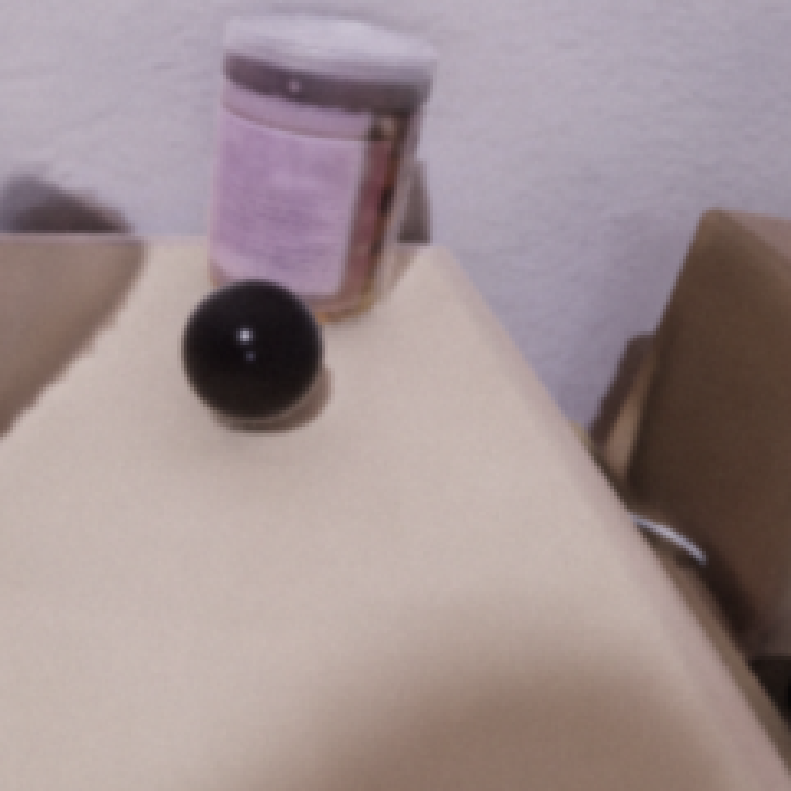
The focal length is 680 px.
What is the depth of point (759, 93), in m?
0.40
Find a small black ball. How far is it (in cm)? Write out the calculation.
Pixel: (257, 323)
Endpoints: (180, 351), (324, 351)
Size in pixels = 324 - 180 = 144 px
True size ~ 4.6 cm
Distance from the camera = focal length * true size / size in pixels = 680 * 4.6 / 144 = 21.7 cm
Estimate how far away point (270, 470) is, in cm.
21.3
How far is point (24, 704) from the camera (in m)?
0.13
